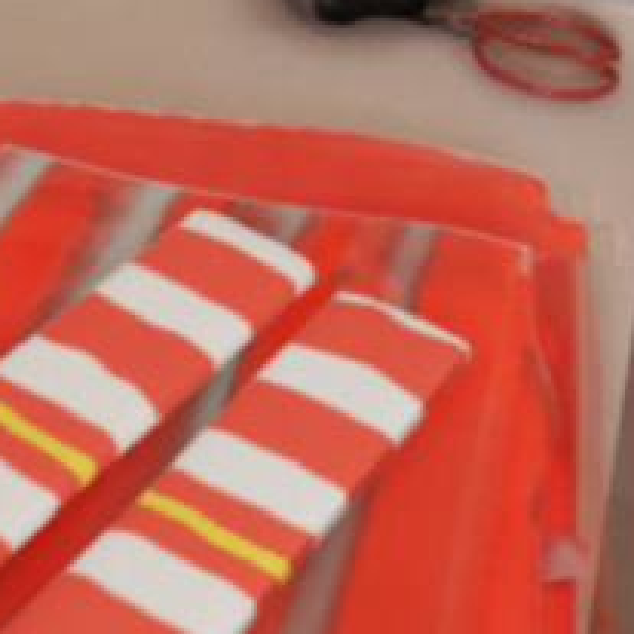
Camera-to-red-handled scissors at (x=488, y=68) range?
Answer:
~0.912 m
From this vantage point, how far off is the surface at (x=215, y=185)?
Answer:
~0.752 m
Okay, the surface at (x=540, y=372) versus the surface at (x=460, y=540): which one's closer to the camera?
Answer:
The surface at (x=460, y=540)
